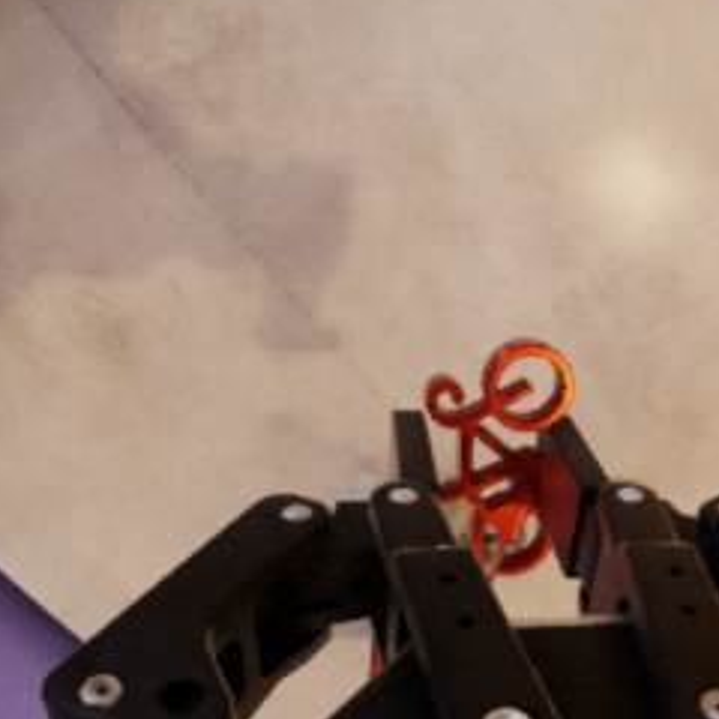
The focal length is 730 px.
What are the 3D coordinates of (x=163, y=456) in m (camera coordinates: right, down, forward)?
(-0.089, 0.043, 0.320)

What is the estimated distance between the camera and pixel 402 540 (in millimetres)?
109

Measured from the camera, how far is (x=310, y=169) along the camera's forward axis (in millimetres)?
271

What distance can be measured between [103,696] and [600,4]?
0.881 feet

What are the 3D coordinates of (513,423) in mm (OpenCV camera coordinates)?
(34, 14, 158)

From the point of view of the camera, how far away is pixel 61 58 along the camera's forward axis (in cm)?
25.2

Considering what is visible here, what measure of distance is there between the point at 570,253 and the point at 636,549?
201mm

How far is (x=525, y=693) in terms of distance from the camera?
0.240 ft

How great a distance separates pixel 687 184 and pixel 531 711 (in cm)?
25.3

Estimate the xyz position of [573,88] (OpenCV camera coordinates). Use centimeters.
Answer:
(8.0, -10.3, 25.6)

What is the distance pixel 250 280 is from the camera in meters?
0.29

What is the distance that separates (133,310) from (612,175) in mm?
200

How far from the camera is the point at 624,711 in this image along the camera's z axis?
7.8 centimetres

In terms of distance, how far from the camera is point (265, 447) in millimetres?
318

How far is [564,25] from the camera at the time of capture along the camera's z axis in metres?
0.25

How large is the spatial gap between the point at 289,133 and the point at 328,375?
100 mm

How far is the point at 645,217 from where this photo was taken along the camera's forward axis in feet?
0.90
